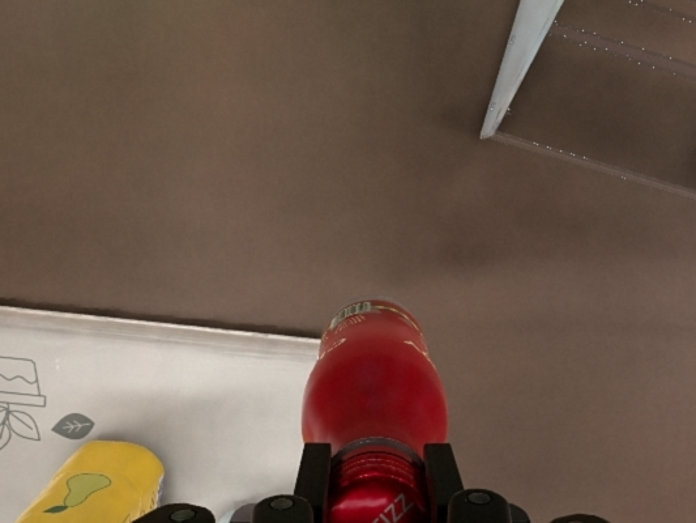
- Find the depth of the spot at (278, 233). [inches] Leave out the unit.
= 18.5
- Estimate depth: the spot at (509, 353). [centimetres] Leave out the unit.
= 47.8
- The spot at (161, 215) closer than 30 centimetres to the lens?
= no
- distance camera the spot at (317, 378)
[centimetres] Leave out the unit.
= 22.6
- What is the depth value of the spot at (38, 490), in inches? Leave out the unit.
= 19.1
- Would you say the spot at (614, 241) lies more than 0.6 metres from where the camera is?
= no
